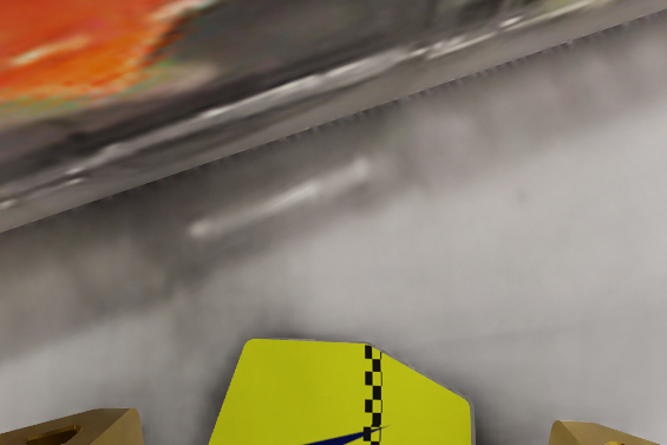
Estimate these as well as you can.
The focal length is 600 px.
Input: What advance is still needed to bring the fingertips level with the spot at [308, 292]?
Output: 3.3 cm.
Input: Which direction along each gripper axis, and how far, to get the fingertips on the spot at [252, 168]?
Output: Left: 2.0 cm, up: 2.7 cm and forward: 4.7 cm.
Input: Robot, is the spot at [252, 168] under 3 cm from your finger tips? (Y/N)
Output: N.
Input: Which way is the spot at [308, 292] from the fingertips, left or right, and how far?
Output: Left: 0.8 cm.
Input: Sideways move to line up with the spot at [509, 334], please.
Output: Right: 3.2 cm.
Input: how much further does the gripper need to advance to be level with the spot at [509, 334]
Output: 2.9 cm.
